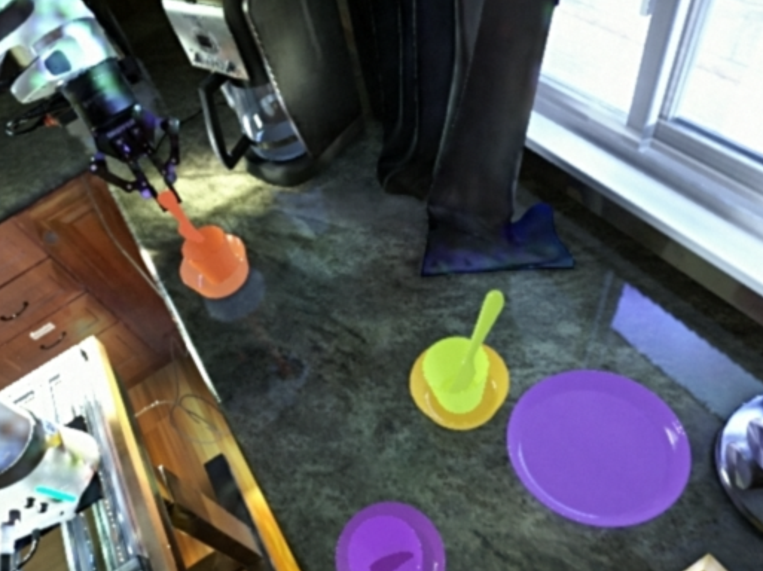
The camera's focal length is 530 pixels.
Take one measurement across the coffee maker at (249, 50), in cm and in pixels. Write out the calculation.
True span: about 26.1 cm
Edge pixels: (193, 64), (343, 28)
Span in pixels = sqrt((343 - 193)^2 + (64 - 28)^2) = 154 px
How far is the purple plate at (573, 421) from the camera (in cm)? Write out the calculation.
True span: about 18.3 cm
Edge pixels: (598, 372), (598, 526)
Span in pixels = 526 - 372 = 154 px
Depth = focal length * true span / span in pixels = 530 * 18.3 / 154 = 63.0 cm
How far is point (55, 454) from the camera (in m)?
0.815
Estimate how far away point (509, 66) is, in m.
0.588
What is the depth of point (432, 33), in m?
0.744
